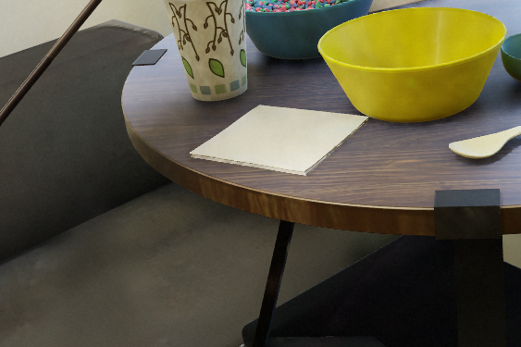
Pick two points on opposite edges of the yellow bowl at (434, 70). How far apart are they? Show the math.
Physical size ≈ 14.5 cm
Edges: (331, 70), (494, 59)
Size in pixels = √((494 - 331)² + (70 - 59)²) = 163 px
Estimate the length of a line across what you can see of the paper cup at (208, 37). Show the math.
Physical size ≈ 7.1 cm
Edges: (175, 37), (245, 37)
Size in pixels = 245 - 175 = 70 px
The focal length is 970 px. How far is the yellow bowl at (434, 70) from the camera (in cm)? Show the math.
Depth = focal length · physical size / size in pixels = 970 · 14.5 / 163 = 86.3 cm
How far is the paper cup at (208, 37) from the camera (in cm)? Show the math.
Depth = focal length · physical size / size in pixels = 970 · 7.1 / 70 = 98.4 cm
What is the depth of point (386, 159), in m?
0.821
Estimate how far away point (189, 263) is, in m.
1.932
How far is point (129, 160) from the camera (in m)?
2.208
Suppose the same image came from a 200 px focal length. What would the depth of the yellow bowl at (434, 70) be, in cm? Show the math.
Depth = focal length · physical size / size in pixels = 200 · 14.5 / 163 = 17.8 cm
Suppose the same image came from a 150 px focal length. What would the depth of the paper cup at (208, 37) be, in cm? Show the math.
Depth = focal length · physical size / size in pixels = 150 · 7.1 / 70 = 15.2 cm
